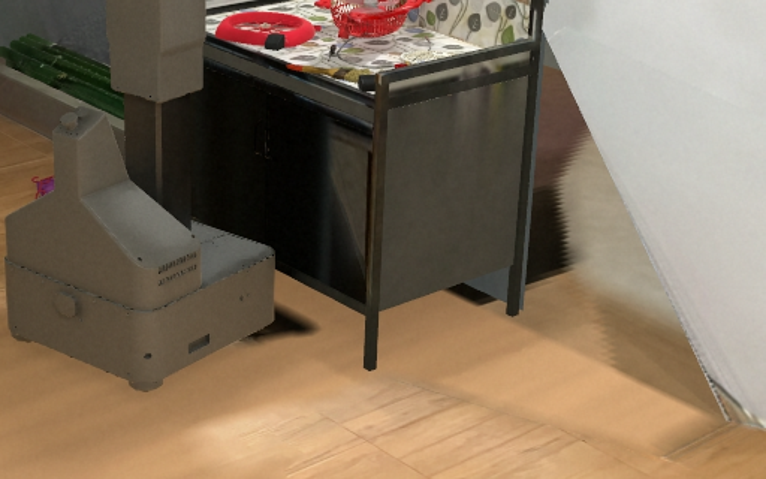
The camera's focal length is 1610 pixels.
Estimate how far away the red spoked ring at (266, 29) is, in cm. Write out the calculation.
Physical span ~ 24.3 cm
Edges: (220, 23), (313, 36)
Apparent span = sqrt((313 - 220)**2 + (36 - 23)**2) = 94 px
Depth = focal length * physical span / apparent span = 1610 * 24.3 / 94 = 416.2 cm
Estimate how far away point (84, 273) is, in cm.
377.4
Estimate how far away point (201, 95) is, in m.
4.26
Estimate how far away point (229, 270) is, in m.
3.94
